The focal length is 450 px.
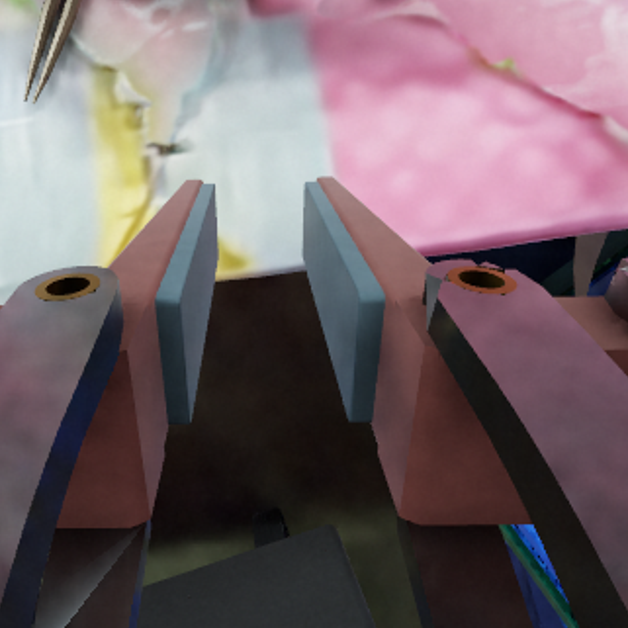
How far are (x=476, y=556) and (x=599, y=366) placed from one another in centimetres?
2.8

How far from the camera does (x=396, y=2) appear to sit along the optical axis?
16.1 centimetres

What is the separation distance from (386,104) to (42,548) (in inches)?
6.75

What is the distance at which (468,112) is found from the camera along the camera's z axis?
16.8 cm

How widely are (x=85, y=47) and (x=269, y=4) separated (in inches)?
2.79

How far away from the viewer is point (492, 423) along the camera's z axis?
3.3cm

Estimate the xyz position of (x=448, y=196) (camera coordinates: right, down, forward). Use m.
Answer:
(0.045, -0.046, 0.168)

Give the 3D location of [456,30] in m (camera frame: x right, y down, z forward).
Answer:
(0.051, -0.109, 0.165)

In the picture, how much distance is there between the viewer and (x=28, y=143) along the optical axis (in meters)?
0.142

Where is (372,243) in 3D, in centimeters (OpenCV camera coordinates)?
(0.7, -1.2, 6.7)

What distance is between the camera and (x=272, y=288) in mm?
830

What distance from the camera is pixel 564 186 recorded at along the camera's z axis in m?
0.175

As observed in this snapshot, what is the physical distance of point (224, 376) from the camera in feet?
2.706

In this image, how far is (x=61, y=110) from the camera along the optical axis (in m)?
0.143

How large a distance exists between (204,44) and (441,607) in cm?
17.2

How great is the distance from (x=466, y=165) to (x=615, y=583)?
0.167m

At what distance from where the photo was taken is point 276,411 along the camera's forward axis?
0.844 meters
